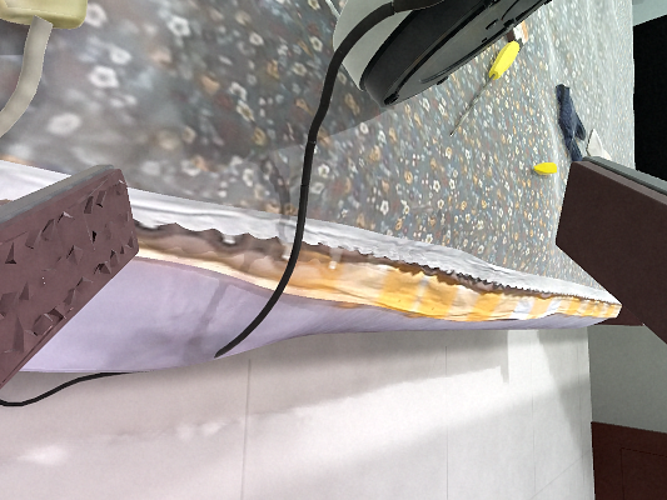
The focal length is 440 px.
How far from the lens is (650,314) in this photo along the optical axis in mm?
68

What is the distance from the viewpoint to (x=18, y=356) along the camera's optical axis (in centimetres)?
6.3

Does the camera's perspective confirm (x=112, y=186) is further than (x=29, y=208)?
Yes

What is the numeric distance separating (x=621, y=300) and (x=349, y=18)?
24.4 centimetres

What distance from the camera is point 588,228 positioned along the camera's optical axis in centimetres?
8.5

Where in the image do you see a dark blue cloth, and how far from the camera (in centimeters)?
[568, 121], 82.0 centimeters

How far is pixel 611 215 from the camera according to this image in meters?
0.078

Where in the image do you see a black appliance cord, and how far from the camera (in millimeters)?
[379, 16], 215 millimeters

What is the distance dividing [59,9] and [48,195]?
0.529ft

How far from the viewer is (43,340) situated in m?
0.068

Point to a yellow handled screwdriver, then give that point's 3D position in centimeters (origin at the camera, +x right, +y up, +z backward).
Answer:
(511, 50), at (24.1, 27.1, -58.8)

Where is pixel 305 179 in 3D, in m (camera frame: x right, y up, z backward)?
(-0.019, 0.050, -0.312)

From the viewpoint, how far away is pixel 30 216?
0.067m

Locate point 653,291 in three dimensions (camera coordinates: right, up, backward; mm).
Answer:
(50, -7, -67)

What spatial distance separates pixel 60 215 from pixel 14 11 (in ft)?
0.525

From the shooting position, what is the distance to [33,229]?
0.067 meters

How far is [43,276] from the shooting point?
68 millimetres

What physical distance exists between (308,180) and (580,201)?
239mm

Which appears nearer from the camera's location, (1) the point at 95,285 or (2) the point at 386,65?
(1) the point at 95,285

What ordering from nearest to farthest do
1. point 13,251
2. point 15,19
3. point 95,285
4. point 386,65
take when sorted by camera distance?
point 13,251 → point 95,285 → point 15,19 → point 386,65
